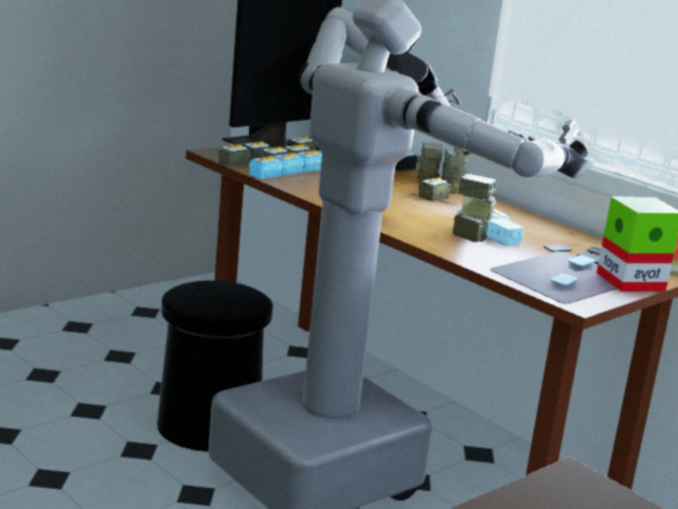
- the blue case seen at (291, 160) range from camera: 12.2 ft.
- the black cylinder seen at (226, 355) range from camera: 11.1 ft.
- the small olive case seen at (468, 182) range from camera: 10.5 ft.
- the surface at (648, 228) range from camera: 9.5 ft.
